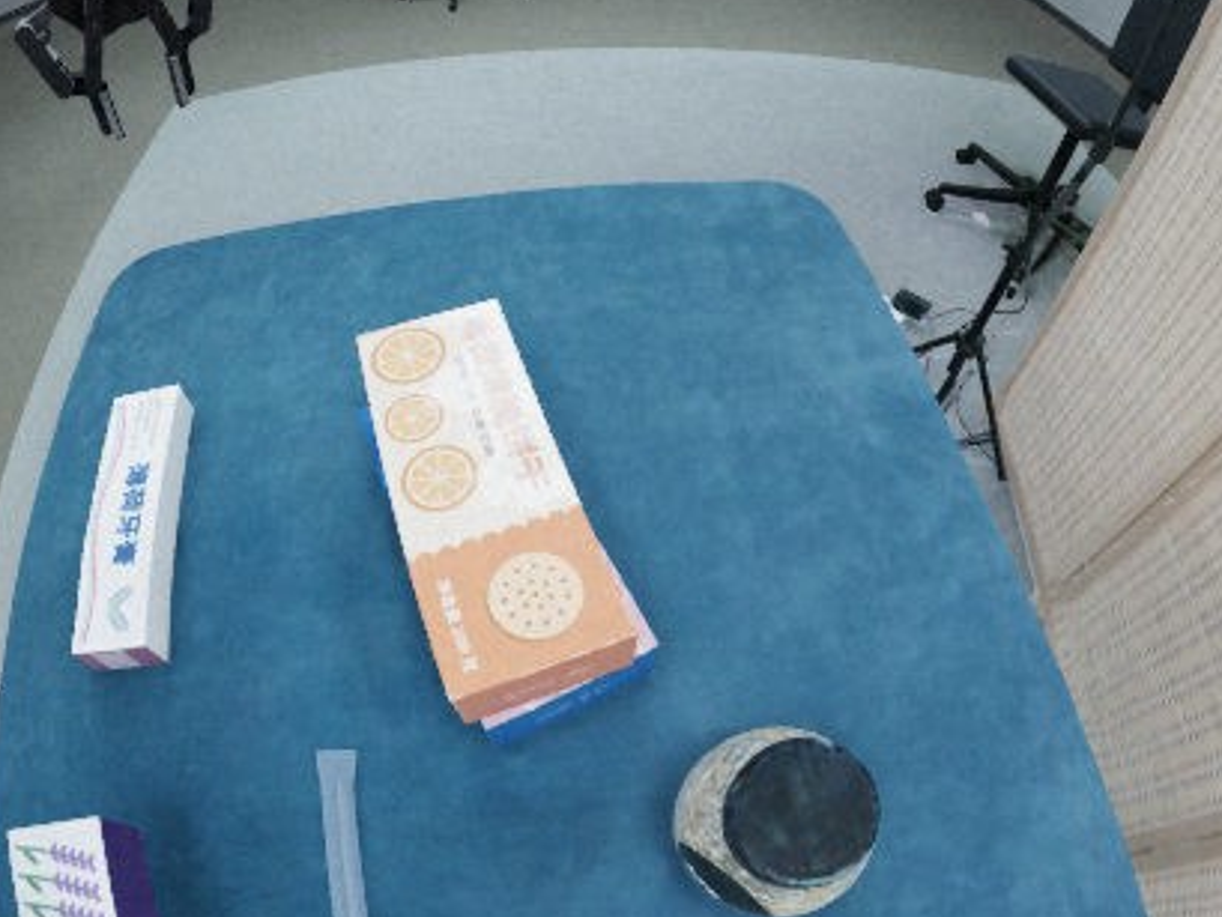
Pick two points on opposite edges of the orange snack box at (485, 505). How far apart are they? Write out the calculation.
Physical span ~ 8.7 cm
Edges: (400, 534), (569, 477)
Span in pixels = sqrt((569 - 400)**2 + (534 - 477)**2) = 178 px
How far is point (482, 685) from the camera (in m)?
0.279
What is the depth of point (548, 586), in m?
0.310
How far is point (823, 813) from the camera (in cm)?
26.6
